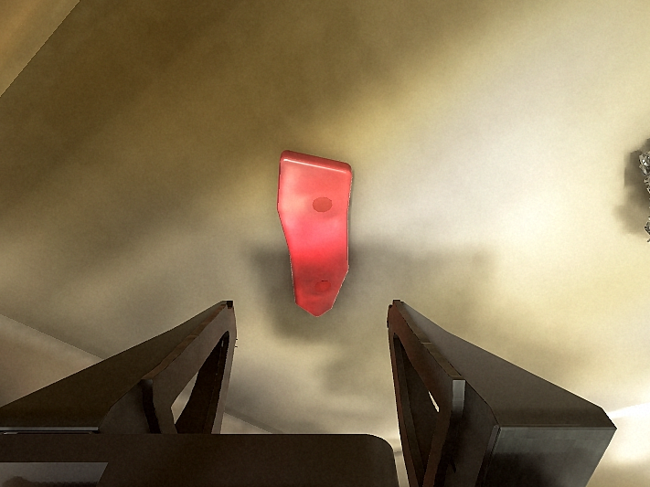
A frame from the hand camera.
**Estimate depth: the point at <101, 374>. (Unit: centimeters) Leave out the unit.**
8.2

**Estimate depth: the point at <137, 367>. (Unit: centimeters) Leave out the unit.**
8.5

**Estimate depth: the point at <210, 431>. (Unit: centimeters) Leave out the unit.**
11.7

**Estimate depth: the point at <170, 431>. (Unit: centimeters) Leave out the unit.**
8.9

**Estimate depth: the point at <508, 413>. (Unit: centimeters) Leave out the unit.**
6.9

**Estimate depth: the point at <425, 362>. (Unit: centimeters) Leave out the unit.**
9.7

